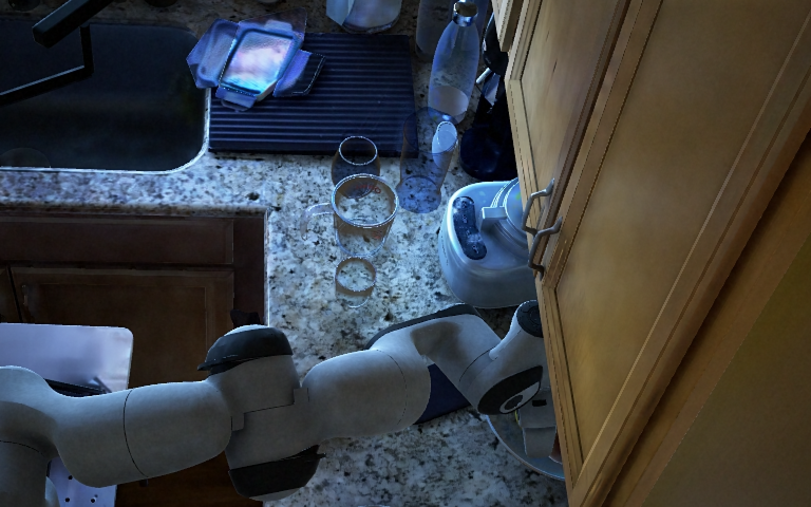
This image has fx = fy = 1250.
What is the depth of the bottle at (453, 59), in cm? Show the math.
True span ≈ 8.4 cm
Edge pixels: (434, 55), (478, 64)
Span in pixels = √((478 - 434)² + (64 - 55)²) = 45 px
Depth = focal length × true span / span in pixels = 1250 × 8.4 / 45 = 233.3 cm
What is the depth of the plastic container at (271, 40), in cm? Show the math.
True span ≈ 23.6 cm
Edge pixels: (190, 68), (309, 52)
Span in pixels = √((309 - 190)² + (68 - 52)²) = 120 px
Depth = focal length × true span / span in pixels = 1250 × 23.6 / 120 = 245.8 cm
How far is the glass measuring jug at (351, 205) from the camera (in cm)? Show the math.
True span ≈ 13.8 cm
Edge pixels: (338, 246), (363, 174)
Span in pixels = √((363 - 338)² + (246 - 174)²) = 76 px
Depth = focal length × true span / span in pixels = 1250 × 13.8 / 76 = 227.0 cm
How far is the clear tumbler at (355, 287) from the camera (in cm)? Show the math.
True span ≈ 8.8 cm
Edge pixels: (355, 256), (355, 308)
Span in pixels = 308 - 256 = 52 px
Depth = focal length × true span / span in pixels = 1250 × 8.8 / 52 = 211.5 cm
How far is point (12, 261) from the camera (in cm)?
239.6
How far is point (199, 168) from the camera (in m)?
2.304
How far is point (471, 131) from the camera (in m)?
2.410
